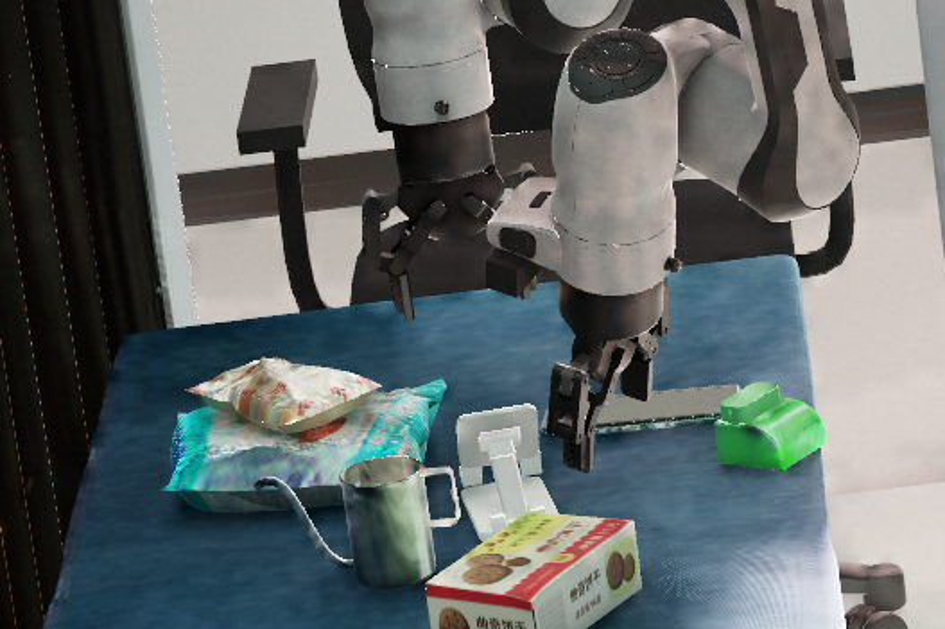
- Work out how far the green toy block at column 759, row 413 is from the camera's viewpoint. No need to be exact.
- 14 feet
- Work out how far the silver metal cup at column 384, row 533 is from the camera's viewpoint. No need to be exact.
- 13 feet
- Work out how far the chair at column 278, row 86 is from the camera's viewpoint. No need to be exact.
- 19 feet
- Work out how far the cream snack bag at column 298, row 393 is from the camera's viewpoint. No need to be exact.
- 14 feet
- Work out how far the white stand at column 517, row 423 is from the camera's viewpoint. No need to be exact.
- 14 feet
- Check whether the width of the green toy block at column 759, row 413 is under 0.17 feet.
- no
